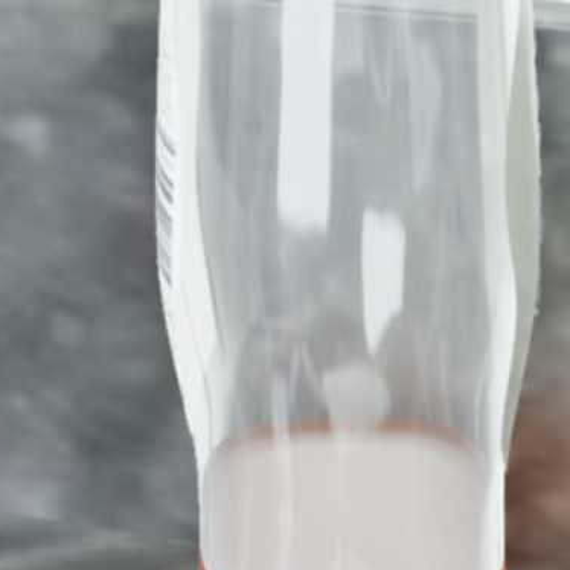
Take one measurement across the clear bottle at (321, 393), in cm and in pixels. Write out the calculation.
Physical size ≈ 5.0 cm
Edges: (181, 393), (519, 393)
Size in pixels = 519 - 181 = 338 px
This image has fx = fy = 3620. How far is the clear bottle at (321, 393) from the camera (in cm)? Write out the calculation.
Distance = focal length · physical size / size in pixels = 3620 · 5.0 / 338 = 53.6 cm
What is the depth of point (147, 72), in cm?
61.8
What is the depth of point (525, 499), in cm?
61.2
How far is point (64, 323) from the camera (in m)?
0.643
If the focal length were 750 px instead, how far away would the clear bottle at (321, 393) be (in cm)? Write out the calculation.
Distance = focal length · physical size / size in pixels = 750 · 5.0 / 338 = 11.1 cm
